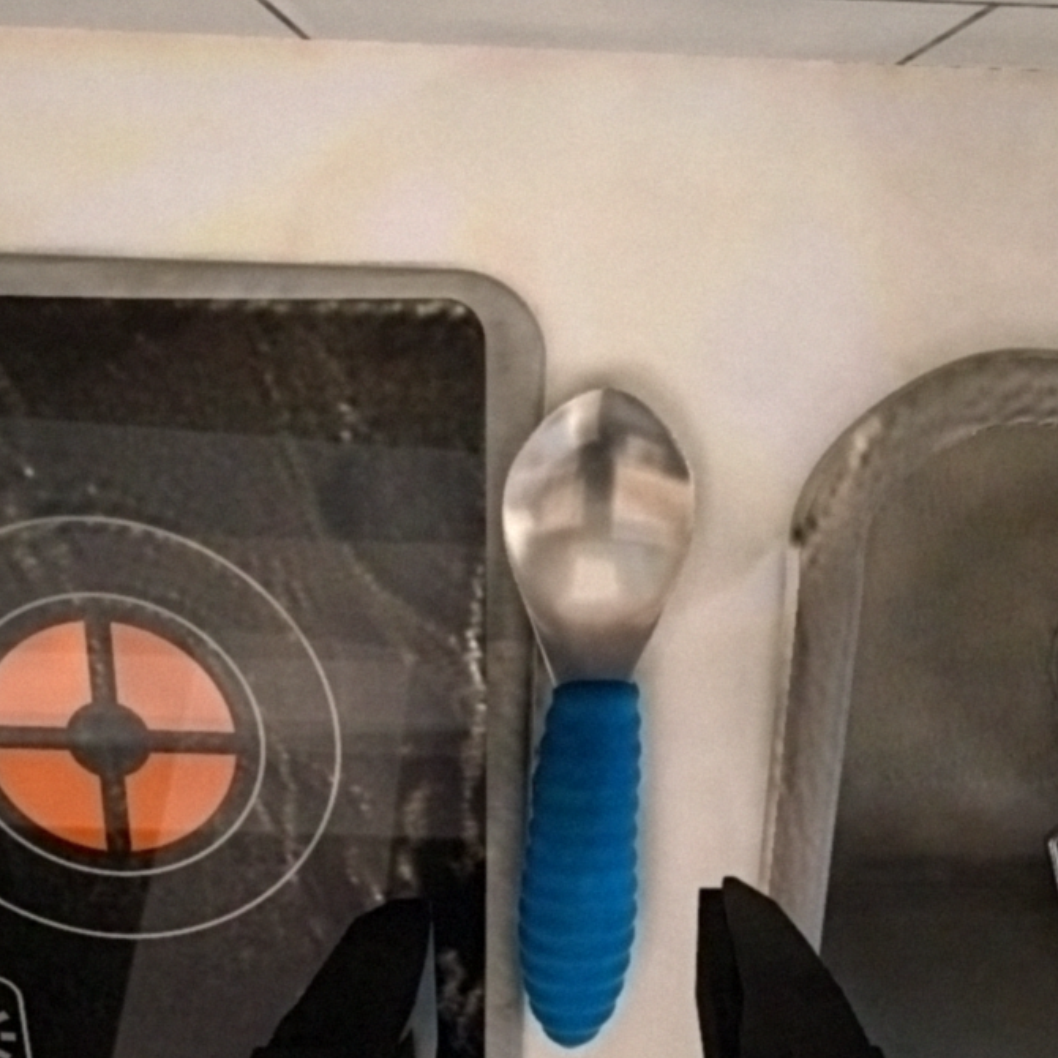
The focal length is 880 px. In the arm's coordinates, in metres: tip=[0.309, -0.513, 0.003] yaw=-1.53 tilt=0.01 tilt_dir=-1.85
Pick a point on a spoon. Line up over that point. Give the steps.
Spoon: pixel (624, 534)
Going straight down, the gripper lands at: (568, 842)
Offset right in the picture ≈ 0.011 m
Offset up in the picture ≈ 0.058 m
Picture right, in the arm's axes = (cos(yaw), sin(yaw)) = (cos(-1.53), sin(-1.53)) = (0.041, -0.999)
Picture up, in the arm's axes = (-sin(yaw), cos(yaw)) = (0.999, 0.041)
Move = offset right × picture right + offset up × picture up = 0.011 × (0.041, -0.999) + 0.058 × (0.999, 0.041) = (0.058, -0.009) m
Target = tip + move = (0.309, -0.513) + (0.058, -0.009) = (0.367, -0.522) m
Length of the move = √(0.058² + (-0.009)²) = 0.059 m
Lined up already (within 0.02 m)? 0.059 ≥ 0.02, so no
